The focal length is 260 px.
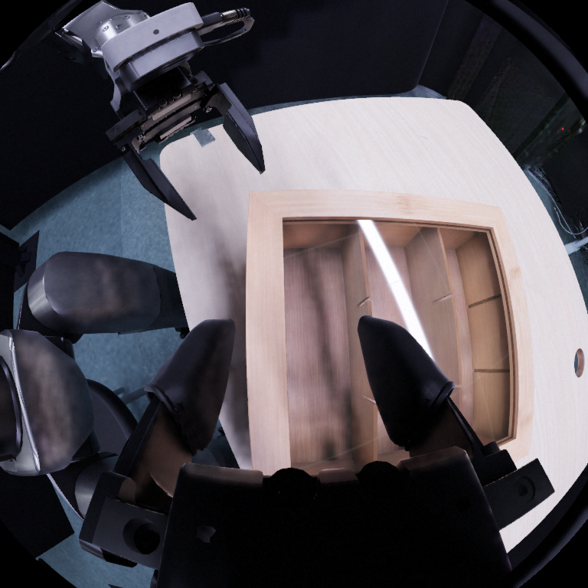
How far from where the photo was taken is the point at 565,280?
252 mm

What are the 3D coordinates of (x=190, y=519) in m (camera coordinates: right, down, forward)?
(-0.010, 0.021, 0.016)

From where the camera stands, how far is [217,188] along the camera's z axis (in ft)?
0.895

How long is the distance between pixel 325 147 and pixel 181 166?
0.190 metres

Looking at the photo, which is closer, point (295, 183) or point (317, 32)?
point (295, 183)

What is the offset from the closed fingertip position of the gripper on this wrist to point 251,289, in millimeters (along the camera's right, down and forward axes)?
(-27, -14, 51)

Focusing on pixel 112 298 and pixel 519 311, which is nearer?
pixel 519 311

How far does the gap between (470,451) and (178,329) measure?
53.7 centimetres

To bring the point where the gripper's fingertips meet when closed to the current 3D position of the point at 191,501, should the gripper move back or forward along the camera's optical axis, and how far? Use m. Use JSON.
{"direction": "back", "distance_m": 0.086}

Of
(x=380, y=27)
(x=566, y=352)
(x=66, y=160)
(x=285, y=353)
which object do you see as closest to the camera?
(x=285, y=353)

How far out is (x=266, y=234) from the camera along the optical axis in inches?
6.45

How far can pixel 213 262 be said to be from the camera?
25.0 cm

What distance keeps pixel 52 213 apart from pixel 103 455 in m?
1.634

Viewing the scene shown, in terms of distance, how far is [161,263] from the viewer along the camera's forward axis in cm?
90.9

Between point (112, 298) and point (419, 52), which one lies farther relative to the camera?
point (419, 52)

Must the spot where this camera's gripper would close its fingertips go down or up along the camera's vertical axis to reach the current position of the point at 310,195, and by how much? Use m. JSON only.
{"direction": "up", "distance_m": 0.081}

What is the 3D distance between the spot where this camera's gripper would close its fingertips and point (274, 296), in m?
0.053

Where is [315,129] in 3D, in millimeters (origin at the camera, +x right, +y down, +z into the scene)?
(29, -227, 299)

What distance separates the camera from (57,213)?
3.248 feet

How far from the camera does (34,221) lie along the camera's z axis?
3.240 ft

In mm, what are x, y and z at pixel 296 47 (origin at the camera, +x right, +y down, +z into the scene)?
(11, -995, 689)

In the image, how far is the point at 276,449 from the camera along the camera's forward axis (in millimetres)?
131

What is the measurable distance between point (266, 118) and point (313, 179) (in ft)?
0.451

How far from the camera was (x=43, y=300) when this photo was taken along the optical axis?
0.548 feet

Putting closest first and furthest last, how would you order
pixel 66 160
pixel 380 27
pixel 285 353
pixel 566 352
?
pixel 285 353 < pixel 566 352 < pixel 380 27 < pixel 66 160

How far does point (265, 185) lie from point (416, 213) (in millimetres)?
175

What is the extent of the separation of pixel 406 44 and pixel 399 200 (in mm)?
1300
